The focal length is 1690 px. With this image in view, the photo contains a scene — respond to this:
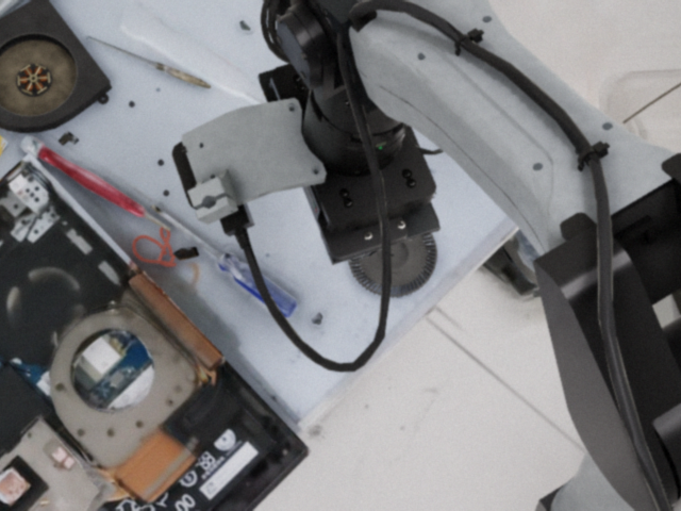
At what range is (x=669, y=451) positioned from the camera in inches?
25.79

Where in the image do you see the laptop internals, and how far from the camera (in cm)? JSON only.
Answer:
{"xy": [43, 484], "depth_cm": 102.8}

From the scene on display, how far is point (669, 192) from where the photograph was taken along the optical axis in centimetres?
65.4

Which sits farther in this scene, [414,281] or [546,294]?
[414,281]

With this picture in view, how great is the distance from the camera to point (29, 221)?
1.09 m

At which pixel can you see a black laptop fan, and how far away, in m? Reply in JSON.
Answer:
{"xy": [46, 71], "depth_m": 1.156}

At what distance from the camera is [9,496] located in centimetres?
102.5

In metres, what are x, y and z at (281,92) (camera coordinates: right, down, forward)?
(-0.034, -0.093, 0.963)

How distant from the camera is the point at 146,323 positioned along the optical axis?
1.07 m

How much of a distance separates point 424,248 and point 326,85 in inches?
12.28

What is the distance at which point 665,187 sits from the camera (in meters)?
0.65

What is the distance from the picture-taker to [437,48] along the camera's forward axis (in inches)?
29.03

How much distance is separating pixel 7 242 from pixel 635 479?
54.1 centimetres

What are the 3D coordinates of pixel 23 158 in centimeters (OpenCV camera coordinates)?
(-20.5, -6.3, 109.6)

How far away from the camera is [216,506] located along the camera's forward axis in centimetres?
105.3

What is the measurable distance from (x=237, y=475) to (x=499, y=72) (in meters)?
0.42

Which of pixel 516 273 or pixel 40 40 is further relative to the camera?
pixel 516 273

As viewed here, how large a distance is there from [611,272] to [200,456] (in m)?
0.49

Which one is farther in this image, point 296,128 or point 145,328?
point 145,328

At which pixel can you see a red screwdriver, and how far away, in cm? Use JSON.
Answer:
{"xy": [86, 177], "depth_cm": 112.2}

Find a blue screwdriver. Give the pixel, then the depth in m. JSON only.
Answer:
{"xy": [243, 274], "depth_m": 1.100}
